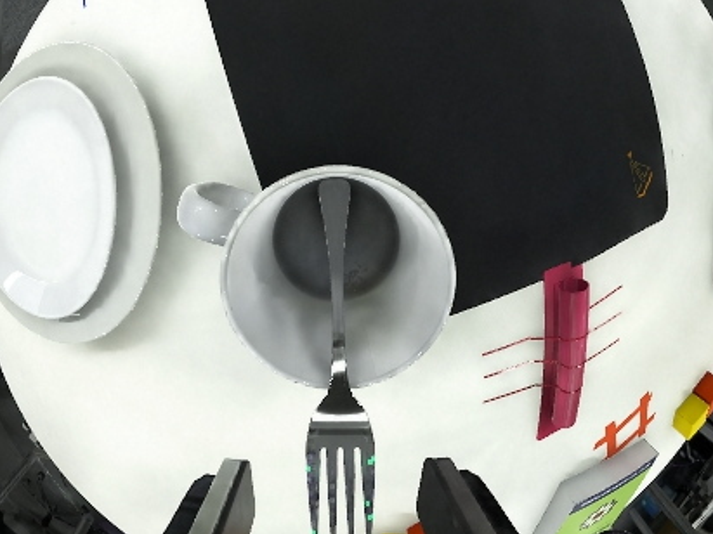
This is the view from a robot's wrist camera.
spatial distance the spot at [167, 165] to the silver fork near [344, 423]: 0.193 m.
the dark pink roll near [557, 283] z-depth: 0.243 m.
the small white plate near [21, 212] distance to camera: 0.173 m.
d(the spot at [58, 89], the small white plate near [21, 212]): 0.108 m.
the spot at [124, 170] camera distance: 0.179 m.
camera depth of the silver fork near [344, 423]: 0.122 m.
range delta the spot at [531, 489] minus the spot at [167, 165]: 0.138 m.
